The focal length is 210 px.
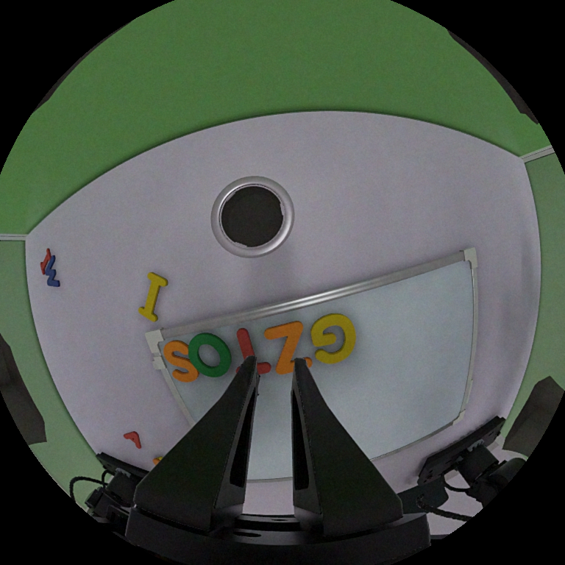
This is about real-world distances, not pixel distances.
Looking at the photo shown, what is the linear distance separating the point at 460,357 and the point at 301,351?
19.0 centimetres

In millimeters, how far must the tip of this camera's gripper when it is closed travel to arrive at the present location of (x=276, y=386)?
93

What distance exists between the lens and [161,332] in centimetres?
16.6

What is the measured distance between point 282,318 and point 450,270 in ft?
0.552

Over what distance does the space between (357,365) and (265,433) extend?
0.120m

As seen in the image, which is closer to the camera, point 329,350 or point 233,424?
point 233,424

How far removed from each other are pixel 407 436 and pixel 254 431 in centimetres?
19.3

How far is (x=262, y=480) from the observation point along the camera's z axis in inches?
7.44

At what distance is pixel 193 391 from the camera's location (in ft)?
0.574

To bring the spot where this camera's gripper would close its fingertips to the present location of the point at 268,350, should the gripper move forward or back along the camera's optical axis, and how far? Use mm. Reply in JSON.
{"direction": "forward", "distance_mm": 72}

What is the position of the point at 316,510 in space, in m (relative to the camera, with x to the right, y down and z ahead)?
(0.008, 0.052, 0.026)

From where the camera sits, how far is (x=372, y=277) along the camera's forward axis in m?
0.161

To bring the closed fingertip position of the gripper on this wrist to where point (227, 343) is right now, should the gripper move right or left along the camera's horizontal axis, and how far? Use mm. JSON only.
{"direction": "left", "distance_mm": 43}

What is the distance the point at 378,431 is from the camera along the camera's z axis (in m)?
0.177

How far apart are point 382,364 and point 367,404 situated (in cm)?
4.8

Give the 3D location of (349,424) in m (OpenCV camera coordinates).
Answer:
(0.070, 0.150, 0.176)

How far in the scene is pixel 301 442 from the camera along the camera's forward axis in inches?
2.79

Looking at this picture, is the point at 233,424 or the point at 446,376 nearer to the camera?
the point at 233,424

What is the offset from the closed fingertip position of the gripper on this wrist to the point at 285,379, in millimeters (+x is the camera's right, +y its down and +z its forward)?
(6, 45, 75)

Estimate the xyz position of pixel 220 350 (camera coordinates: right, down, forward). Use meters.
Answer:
(-0.052, 0.057, 0.164)

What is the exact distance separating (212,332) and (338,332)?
10.5cm

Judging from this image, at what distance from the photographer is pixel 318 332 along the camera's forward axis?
160 mm

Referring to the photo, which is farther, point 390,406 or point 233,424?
point 390,406

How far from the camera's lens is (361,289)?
158mm

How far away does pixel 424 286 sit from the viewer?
159 millimetres
